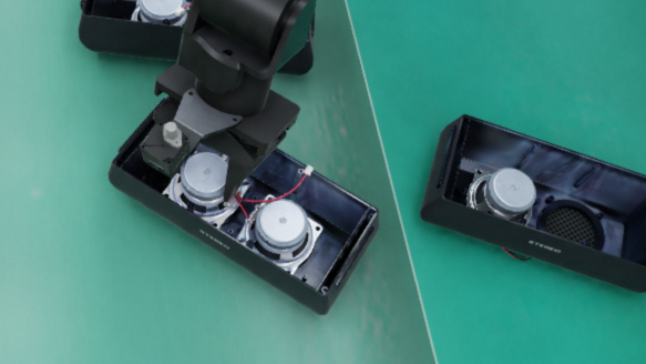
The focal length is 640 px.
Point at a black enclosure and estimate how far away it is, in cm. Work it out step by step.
Location: (584, 215)
Edge pixels: (536, 259), (572, 150)
Size in pixels = √((572 − 536)² + (259 − 150)²) = 115 px
Physical size ≈ 10.9 cm
Depth = focal length × physical size / size in pixels = 640 × 10.9 / 115 = 60.7 cm
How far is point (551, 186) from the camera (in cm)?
65.5
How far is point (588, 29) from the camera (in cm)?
75.1
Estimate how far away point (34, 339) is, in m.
0.547
